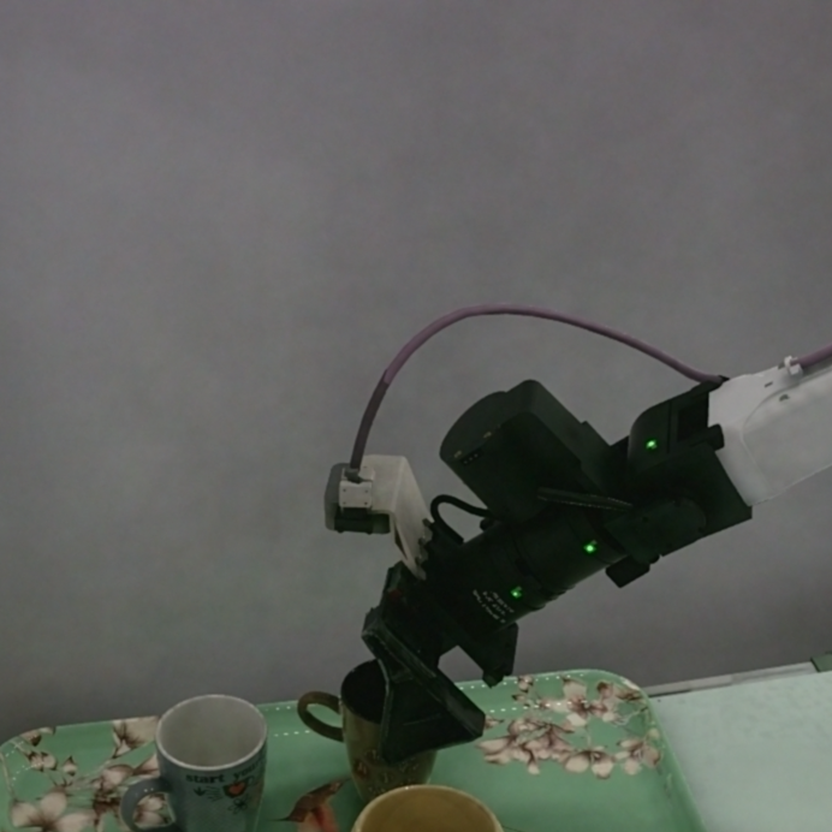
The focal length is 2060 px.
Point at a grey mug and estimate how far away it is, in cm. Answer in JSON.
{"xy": [232, 744], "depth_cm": 131.3}
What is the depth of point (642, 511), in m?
1.16
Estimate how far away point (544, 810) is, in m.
1.35
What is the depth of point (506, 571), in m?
1.22
